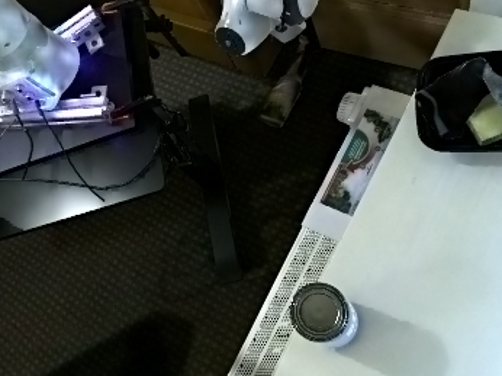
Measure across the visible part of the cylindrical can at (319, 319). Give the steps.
Real span ≈ 7.1 cm
Edge pixels: (303, 336), (343, 296)
Span in pixels = sqrt((343 - 303)^2 + (336 - 296)^2) = 57 px
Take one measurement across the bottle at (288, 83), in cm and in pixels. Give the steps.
Real span ≈ 31.6 cm
Edge pixels: (267, 124), (313, 39)
Span in pixels = sqrt((313 - 267)^2 + (124 - 39)^2) = 97 px
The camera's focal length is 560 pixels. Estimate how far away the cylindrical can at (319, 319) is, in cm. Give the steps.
Distance = focal length * real span / span in pixels = 560 * 7.1 / 57 = 69.8 cm
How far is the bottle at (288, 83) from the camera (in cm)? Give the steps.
Distance = focal length * real span / span in pixels = 560 * 31.6 / 97 = 182.4 cm
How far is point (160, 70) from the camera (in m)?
2.044
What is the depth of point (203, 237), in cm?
176.4
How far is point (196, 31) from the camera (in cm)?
166.7
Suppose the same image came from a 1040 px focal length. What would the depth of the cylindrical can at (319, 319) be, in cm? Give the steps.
Distance = focal length * real span / span in pixels = 1040 * 7.1 / 57 = 129.5 cm
